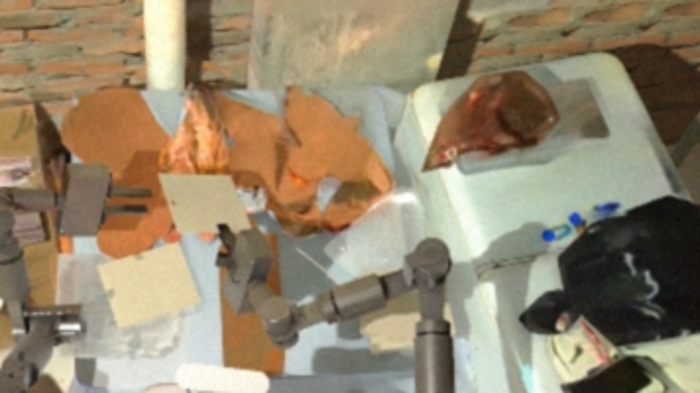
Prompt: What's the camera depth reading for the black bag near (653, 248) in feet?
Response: 8.8

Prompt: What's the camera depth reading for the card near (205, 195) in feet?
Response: 8.5

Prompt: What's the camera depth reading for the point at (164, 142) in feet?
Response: 9.5

